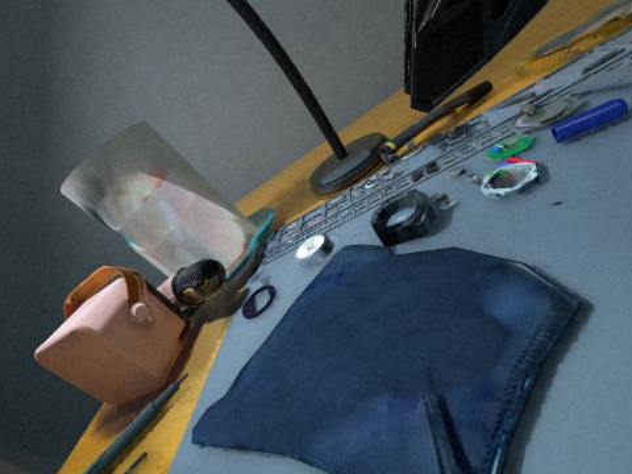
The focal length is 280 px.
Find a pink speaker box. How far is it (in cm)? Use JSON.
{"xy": [125, 358], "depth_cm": 20.8}
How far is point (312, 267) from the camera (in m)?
0.228
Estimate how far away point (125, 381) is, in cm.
22.5
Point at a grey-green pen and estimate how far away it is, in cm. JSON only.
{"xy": [148, 418], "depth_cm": 19.6}
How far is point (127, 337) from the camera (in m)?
0.213
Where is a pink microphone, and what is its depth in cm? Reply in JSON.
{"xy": [188, 285], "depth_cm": 24.2}
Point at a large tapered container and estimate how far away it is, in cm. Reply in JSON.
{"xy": [150, 191], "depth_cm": 28.0}
